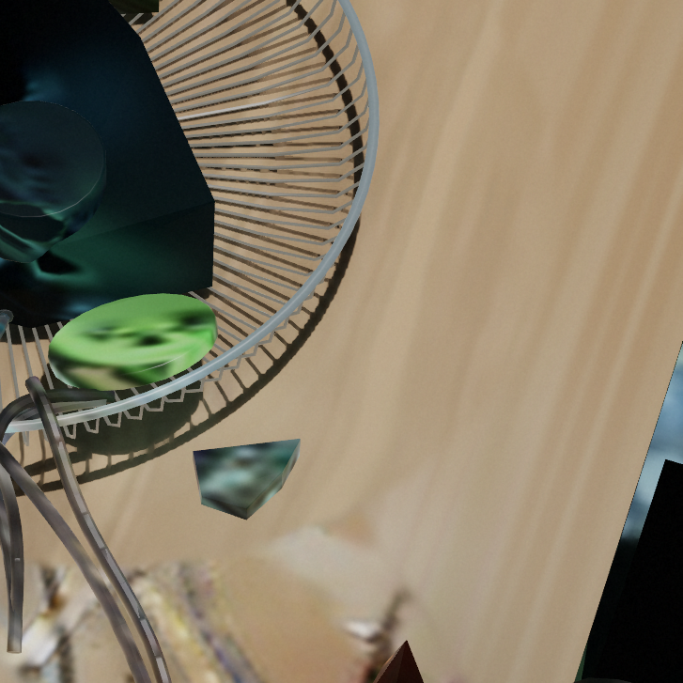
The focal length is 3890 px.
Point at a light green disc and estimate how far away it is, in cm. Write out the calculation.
Position in the image: (182, 323)
Edges: (48, 359), (217, 325)
Apparent span = √((217 − 48)² + (359 − 325)²) = 172 px
Real span ≈ 6.8 cm
Depth = focal length × real span / apparent span = 3890 × 6.8 / 172 = 153.8 cm
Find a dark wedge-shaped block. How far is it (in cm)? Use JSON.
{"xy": [62, 165], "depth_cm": 153.1}
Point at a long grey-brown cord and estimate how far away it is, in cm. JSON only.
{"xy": [107, 600], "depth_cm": 145.8}
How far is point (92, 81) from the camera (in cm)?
157.4
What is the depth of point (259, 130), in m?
1.63
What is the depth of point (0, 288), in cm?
154.7
